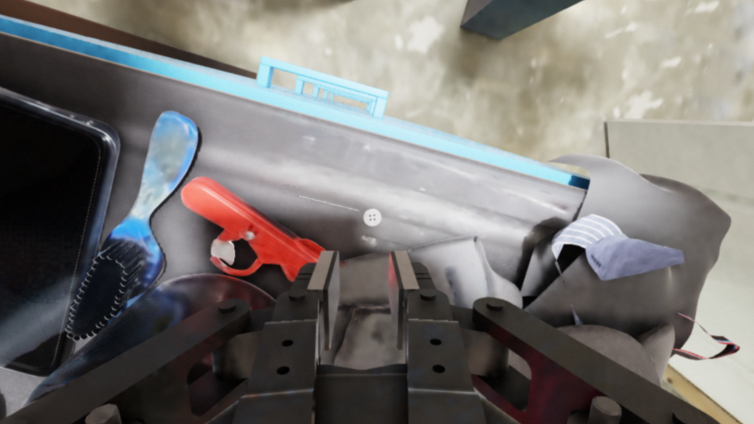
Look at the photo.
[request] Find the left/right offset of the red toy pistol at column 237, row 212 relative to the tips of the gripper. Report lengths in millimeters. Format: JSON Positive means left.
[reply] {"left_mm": 74}
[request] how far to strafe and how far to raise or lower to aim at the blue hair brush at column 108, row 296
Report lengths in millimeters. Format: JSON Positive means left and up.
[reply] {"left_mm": 151, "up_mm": -41}
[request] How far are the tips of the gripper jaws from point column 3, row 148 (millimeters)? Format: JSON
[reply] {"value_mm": 217}
